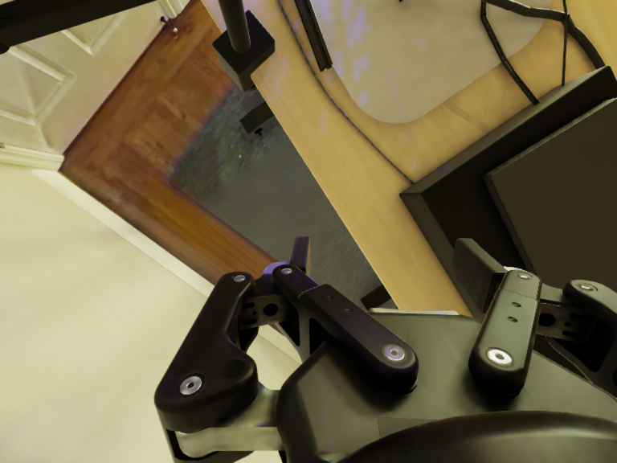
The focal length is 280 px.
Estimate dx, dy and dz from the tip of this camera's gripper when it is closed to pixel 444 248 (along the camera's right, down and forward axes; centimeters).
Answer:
(18.9, 2.1, 30.4)

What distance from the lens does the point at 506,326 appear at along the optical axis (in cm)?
7.8

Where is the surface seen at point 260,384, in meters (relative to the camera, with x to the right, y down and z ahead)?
(-0.013, 0.042, 0.077)

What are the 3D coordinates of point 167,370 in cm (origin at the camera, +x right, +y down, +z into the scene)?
(-3.6, 3.5, 7.1)

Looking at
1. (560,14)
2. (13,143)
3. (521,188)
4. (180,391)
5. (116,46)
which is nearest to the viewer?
(180,391)

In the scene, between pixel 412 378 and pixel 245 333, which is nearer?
pixel 412 378

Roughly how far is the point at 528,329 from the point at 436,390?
0.033m

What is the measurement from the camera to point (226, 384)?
6.7 centimetres

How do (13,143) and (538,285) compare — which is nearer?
(538,285)

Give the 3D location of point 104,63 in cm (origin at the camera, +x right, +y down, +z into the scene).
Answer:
(-83.5, -68.7, 114.9)

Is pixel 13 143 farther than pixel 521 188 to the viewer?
Yes

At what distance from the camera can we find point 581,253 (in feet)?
1.433

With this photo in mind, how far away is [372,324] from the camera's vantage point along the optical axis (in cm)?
7.8

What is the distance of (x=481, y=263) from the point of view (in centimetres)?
12.6

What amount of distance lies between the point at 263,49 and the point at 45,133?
1221 mm

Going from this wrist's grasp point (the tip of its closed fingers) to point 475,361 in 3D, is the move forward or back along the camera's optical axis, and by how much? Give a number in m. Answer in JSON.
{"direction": "back", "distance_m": 0.100}

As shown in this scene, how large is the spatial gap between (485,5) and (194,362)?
0.660 metres

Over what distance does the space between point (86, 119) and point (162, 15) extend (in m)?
0.573

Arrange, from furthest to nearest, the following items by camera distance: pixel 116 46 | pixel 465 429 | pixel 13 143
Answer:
pixel 116 46
pixel 13 143
pixel 465 429

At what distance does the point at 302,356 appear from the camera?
0.106 m

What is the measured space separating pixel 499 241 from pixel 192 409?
50.6 centimetres

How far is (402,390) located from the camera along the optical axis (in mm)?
67

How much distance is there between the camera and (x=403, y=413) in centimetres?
6.3

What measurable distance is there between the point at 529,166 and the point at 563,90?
168mm

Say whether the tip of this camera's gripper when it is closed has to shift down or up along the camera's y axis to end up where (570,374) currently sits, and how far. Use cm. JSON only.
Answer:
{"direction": "down", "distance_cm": 2.9}

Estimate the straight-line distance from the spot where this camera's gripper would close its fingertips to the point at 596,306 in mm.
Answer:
95

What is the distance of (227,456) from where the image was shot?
0.073 metres
